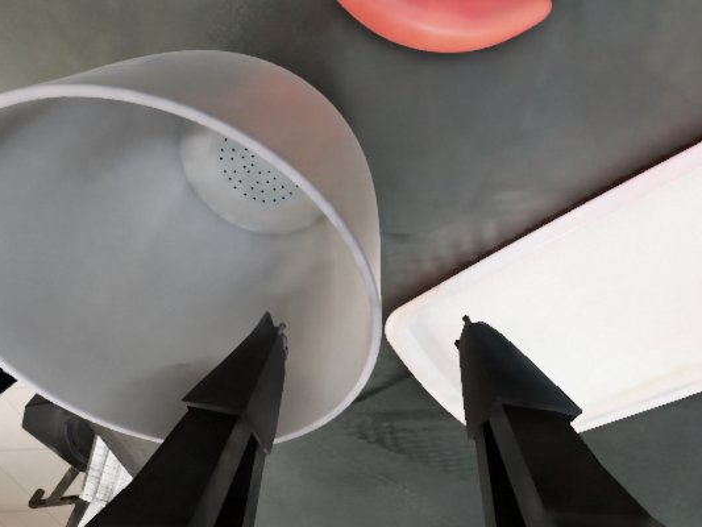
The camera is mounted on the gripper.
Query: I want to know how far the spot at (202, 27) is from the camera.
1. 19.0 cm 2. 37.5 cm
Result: 1. 19.0 cm
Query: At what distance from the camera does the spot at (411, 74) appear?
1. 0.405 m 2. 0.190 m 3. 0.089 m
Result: 2. 0.190 m
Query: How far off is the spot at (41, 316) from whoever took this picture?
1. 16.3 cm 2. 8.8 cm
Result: 1. 16.3 cm
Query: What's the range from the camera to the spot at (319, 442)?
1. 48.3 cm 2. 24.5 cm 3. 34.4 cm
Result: 3. 34.4 cm
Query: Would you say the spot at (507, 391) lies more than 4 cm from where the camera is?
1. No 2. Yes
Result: 2. Yes
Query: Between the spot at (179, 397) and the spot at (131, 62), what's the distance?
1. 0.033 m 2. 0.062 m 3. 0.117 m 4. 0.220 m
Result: 3. 0.117 m
